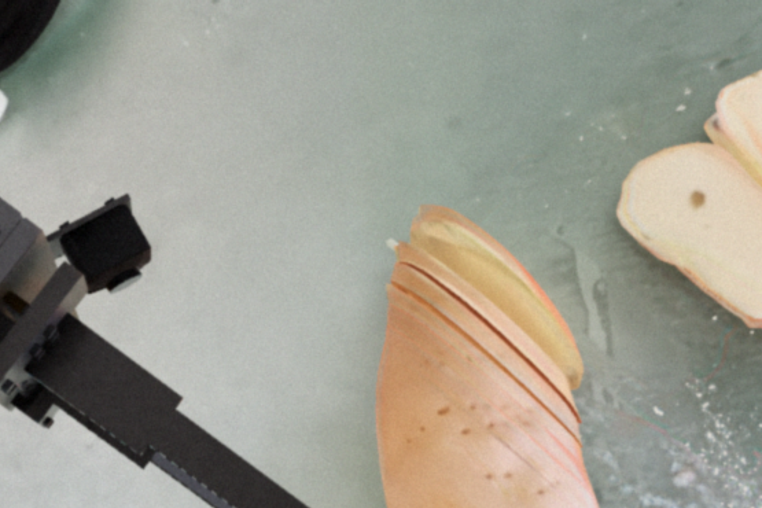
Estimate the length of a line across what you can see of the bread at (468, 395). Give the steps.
Physical span ≈ 14.4 cm
Endpoints: (387, 328), (597, 503)
Span in the image = √((597 - 387)² + (503 - 328)²) = 273 px
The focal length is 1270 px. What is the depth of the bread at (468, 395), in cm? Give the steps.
Distance from the camera = focal length × physical span / span in the image = 1270 × 14.4 / 273 = 67.0 cm
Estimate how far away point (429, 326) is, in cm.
65.9
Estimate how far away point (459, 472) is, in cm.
62.2
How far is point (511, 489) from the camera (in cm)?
61.5
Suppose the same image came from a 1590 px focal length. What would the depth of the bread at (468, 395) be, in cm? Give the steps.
Distance from the camera = focal length × physical span / span in the image = 1590 × 14.4 / 273 = 83.9 cm
